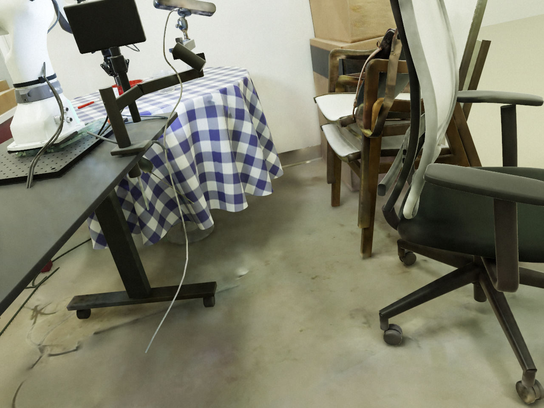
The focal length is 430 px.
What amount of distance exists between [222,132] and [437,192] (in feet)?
2.666

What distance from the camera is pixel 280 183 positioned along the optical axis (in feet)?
8.522

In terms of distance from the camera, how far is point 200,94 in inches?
64.26

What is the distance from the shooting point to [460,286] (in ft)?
4.326

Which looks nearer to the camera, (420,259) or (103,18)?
(103,18)

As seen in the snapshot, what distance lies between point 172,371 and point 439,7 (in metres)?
1.385

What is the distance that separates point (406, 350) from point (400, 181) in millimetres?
555

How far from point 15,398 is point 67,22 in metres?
1.325

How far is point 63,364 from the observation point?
1.525 meters

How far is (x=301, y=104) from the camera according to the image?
8.758ft

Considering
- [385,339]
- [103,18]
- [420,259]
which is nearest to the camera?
[103,18]

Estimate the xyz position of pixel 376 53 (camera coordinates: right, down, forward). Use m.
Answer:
(0.363, -0.520, 1.476)

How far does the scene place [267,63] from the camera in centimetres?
252.9

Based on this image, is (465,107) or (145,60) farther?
(145,60)

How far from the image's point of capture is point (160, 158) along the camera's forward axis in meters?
1.621

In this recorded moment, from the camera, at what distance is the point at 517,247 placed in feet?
3.061

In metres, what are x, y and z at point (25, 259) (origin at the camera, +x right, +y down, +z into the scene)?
(-0.389, 0.087, 0.673)
